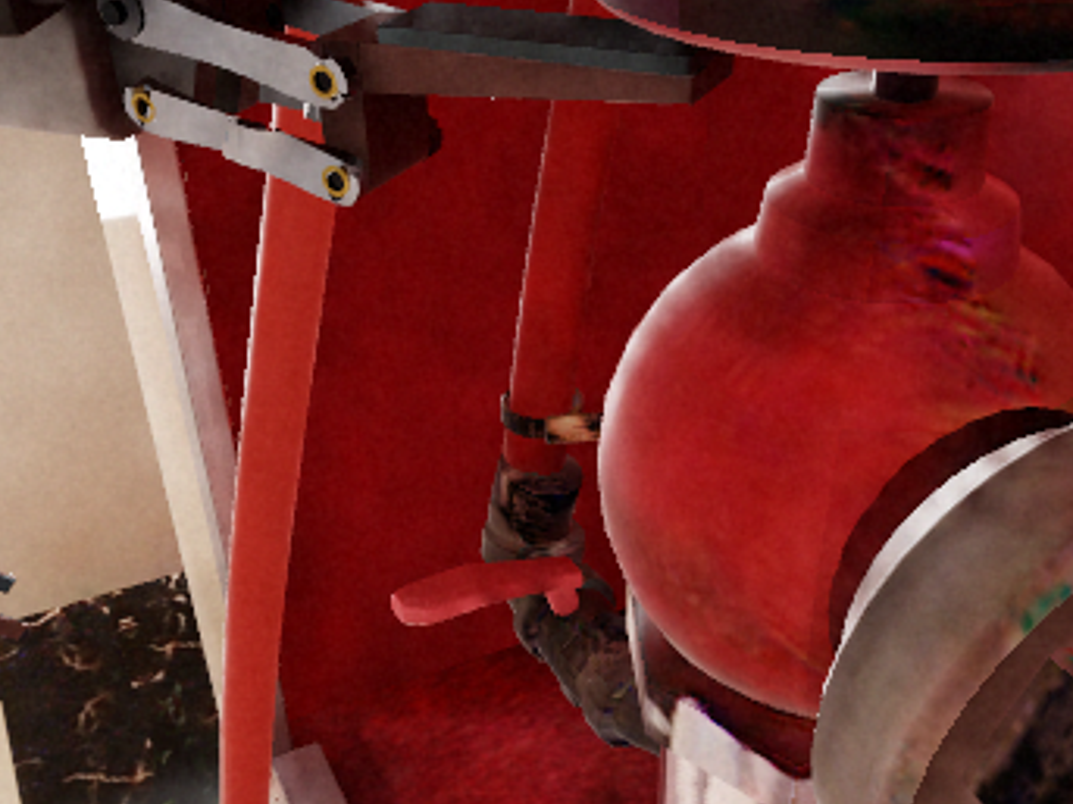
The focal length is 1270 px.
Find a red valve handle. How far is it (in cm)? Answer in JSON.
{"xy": [455, 595], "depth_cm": 41.1}
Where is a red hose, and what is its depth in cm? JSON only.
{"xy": [289, 342], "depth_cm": 38.7}
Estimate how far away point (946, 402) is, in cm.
22.7
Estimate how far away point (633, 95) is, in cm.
20.9
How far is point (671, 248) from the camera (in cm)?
53.0
